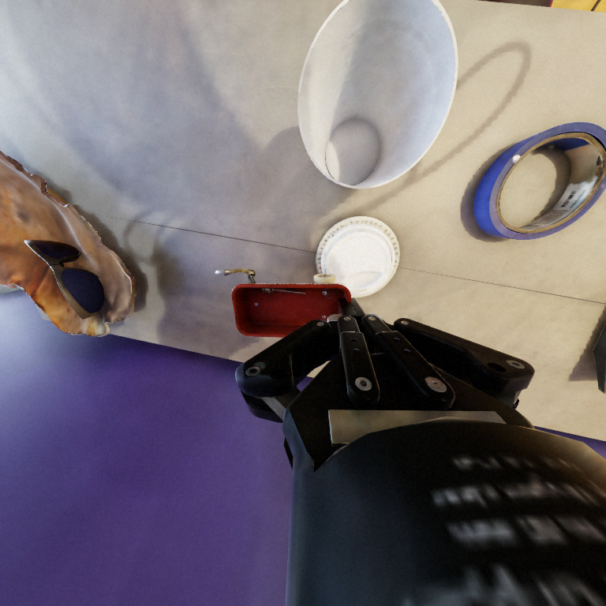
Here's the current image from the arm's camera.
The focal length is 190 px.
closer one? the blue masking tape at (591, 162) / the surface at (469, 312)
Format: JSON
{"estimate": "blue masking tape at (591, 162)"}
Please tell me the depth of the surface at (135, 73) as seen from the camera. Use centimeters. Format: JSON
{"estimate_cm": 20.4}
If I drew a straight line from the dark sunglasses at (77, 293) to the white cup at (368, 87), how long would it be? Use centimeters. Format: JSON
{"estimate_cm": 41.7}
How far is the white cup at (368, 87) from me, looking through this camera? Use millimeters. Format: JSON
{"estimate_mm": 154}
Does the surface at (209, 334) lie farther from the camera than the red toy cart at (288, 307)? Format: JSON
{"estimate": true}
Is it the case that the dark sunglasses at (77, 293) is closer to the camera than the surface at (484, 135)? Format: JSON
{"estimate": false}
